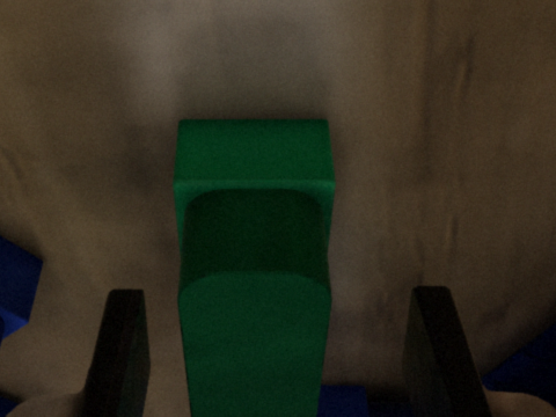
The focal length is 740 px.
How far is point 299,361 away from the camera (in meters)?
0.147

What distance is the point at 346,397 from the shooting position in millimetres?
227

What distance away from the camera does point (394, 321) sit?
207mm

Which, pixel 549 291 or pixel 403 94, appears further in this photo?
pixel 549 291

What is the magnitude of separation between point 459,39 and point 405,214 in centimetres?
4.8

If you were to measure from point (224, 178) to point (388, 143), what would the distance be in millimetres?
40

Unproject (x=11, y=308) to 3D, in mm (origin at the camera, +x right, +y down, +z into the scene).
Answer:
(-62, 23, 168)

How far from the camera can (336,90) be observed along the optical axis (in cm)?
14.8

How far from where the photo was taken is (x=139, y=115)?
5.94 inches

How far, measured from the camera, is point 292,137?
14.8 cm

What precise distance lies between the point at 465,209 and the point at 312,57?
0.057m

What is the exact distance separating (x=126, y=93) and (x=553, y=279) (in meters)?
0.121

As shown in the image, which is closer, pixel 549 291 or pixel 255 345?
pixel 255 345

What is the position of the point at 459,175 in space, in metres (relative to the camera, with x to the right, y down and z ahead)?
(0.041, -0.007, 0.167)

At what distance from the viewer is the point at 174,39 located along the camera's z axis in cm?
13.8

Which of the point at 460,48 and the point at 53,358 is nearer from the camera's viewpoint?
the point at 460,48

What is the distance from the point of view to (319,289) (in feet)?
0.426
